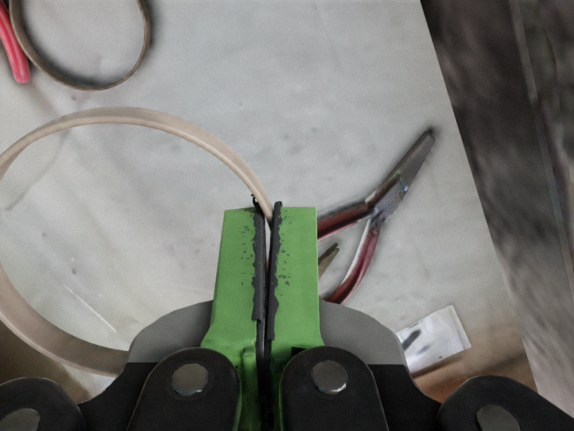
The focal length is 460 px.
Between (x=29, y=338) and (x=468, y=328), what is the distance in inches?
11.50

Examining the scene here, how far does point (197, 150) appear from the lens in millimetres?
251

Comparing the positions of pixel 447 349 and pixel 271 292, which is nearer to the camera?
pixel 271 292

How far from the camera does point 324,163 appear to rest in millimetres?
258

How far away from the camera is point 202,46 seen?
226 mm

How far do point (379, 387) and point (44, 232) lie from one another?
261 mm

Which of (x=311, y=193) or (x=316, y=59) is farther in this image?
(x=311, y=193)

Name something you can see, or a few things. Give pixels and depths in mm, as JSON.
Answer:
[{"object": "small plastic packet", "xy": [449, 333], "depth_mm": 319}, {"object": "brown ring", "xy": [228, 159], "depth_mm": 85}, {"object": "dark red handled pliers", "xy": [401, 180], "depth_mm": 255}]

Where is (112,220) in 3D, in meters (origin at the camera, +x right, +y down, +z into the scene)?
(-0.102, 0.003, 0.268)

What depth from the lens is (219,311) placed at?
6.7 centimetres

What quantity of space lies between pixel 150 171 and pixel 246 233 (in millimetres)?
184

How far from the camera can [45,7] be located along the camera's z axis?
21.4cm

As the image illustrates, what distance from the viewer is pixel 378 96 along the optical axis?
241 millimetres

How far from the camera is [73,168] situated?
0.827 ft

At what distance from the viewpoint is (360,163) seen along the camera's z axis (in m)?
0.259

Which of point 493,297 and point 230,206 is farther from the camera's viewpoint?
point 493,297

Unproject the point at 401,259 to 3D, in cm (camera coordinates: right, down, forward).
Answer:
(7.3, 2.8, 29.1)

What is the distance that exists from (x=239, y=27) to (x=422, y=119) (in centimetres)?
10.8
